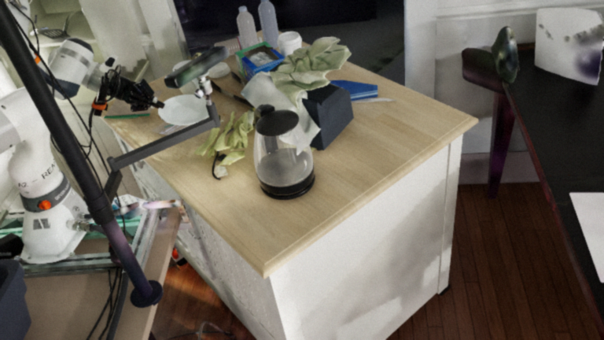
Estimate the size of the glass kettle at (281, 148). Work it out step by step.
Real span ≈ 22.1 cm
Endpoints: (276, 110), (288, 195)
Apparent span = √((288 − 276)² + (195 − 110)²) = 86 px
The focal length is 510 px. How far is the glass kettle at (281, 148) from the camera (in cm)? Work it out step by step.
Depth = focal length × real span ÷ apparent span = 510 × 22.1 ÷ 86 = 131.1 cm
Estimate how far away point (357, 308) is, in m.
1.641
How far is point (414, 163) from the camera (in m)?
1.395
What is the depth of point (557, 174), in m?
1.458
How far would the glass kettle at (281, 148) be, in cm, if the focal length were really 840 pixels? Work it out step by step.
Depth = focal length × real span ÷ apparent span = 840 × 22.1 ÷ 86 = 215.9 cm
